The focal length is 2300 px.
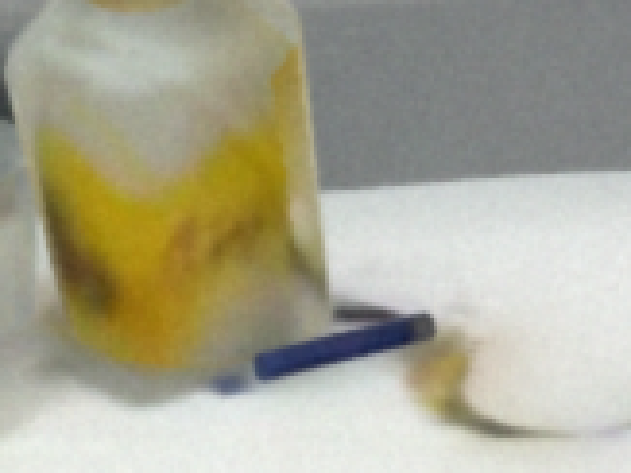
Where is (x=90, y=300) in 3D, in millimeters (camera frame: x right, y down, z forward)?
(-54, 15, 551)

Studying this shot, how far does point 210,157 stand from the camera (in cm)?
52.3

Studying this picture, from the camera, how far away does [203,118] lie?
51.7 centimetres

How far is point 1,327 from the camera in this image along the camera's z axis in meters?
0.562

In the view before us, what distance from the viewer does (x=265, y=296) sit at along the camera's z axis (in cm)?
55.0

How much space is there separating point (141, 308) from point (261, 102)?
2.32 inches

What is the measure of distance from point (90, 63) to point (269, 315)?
0.262 ft

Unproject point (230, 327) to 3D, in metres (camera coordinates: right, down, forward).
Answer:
(-0.020, 0.022, 0.550)

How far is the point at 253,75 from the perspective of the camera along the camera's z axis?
0.521 m

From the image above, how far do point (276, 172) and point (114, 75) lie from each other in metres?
0.047

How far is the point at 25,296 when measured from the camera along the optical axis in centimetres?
56.9

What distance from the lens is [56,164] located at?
0.528 meters

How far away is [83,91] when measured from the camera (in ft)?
1.691

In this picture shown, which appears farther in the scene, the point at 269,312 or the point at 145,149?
the point at 269,312

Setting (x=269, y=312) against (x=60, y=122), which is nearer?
(x=60, y=122)

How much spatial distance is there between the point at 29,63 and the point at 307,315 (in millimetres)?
95
